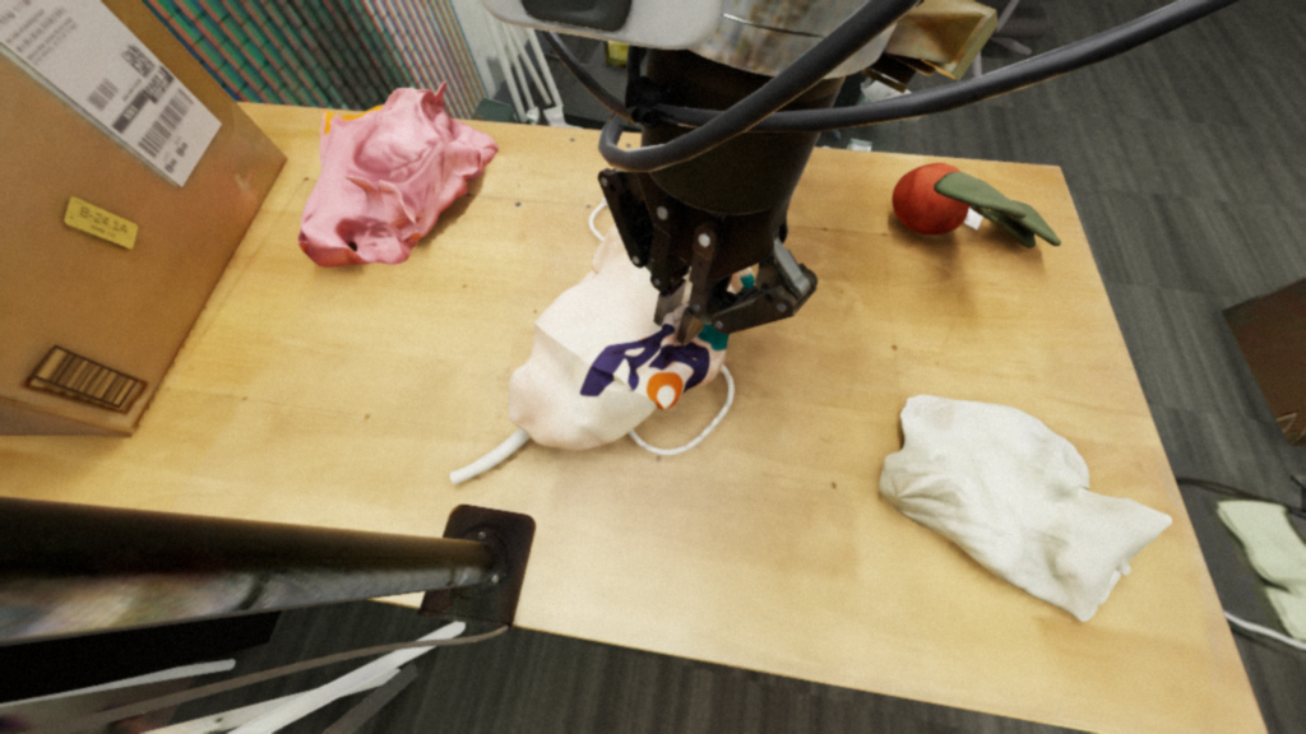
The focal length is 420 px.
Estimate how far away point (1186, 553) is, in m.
0.348
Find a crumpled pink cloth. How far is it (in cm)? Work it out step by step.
Location: (388, 148)
Edge pixels: (306, 254), (442, 98)
Size in the image = sqrt((442 - 306)^2 + (254 - 98)^2) = 207 px
True size: about 24.9 cm
Distance = focal length * true size / size in the image = 420 * 24.9 / 207 = 50.5 cm
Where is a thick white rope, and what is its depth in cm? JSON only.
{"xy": [462, 473], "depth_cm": 38.0}
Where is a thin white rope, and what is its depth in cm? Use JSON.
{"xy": [639, 440], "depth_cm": 39.5}
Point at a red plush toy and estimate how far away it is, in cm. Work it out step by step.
Location: (938, 201)
Edge pixels: (892, 193), (1036, 212)
Size in the image = sqrt((1036 - 892)^2 + (212 - 193)^2) = 145 px
True size: about 15.4 cm
Distance = focal length * true size / size in the image = 420 * 15.4 / 145 = 44.6 cm
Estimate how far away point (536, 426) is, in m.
0.359
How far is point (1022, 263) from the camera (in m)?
0.476
